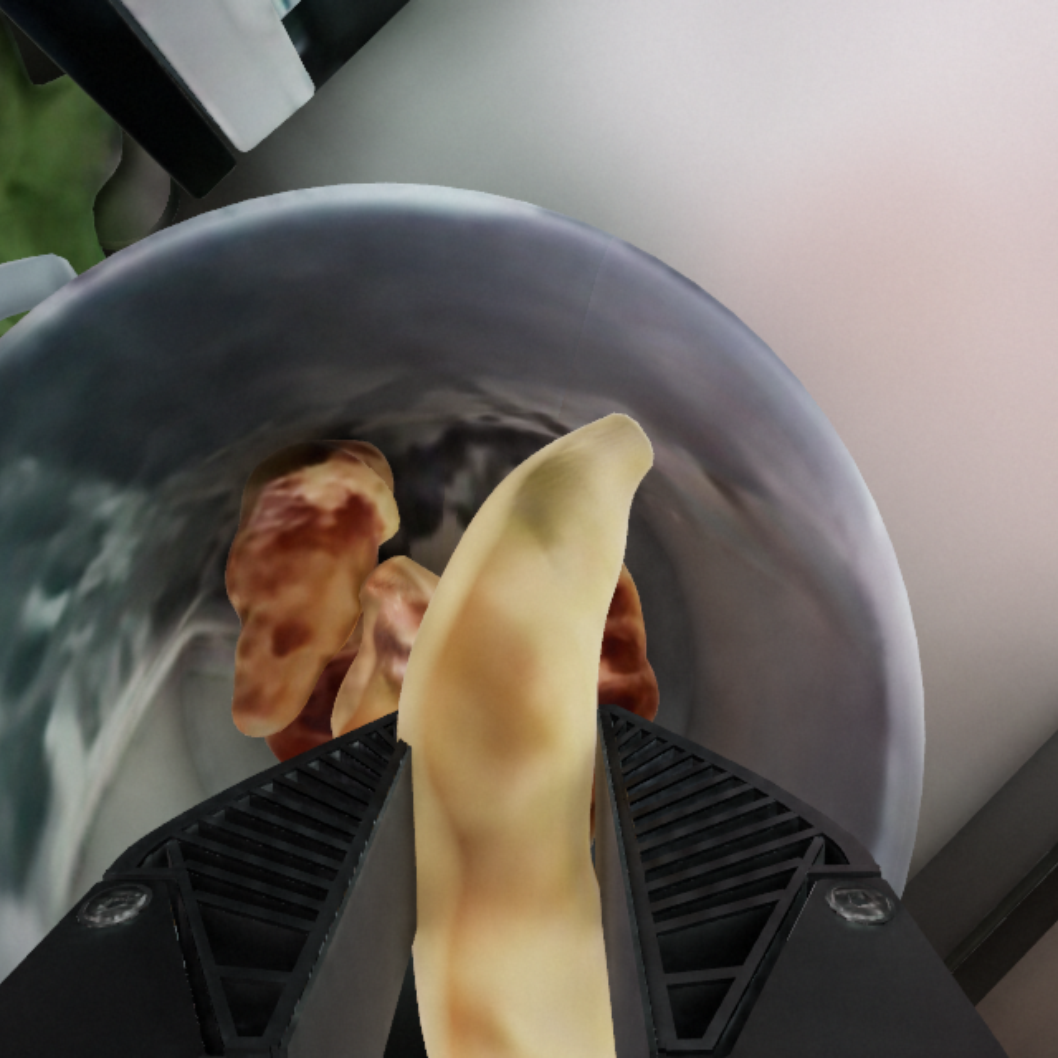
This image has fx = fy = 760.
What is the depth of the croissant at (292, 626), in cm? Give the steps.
True size ≈ 9.0 cm
Edge pixels: (267, 735), (337, 439)
Size in the image = √((337 - 267)² + (735 - 439)²) = 304 px
Distance = focal length · true size / size in the image = 760 · 9.0 / 304 = 22.5 cm
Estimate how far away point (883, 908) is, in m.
0.067
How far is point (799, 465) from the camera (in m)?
0.160
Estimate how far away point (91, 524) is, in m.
0.203
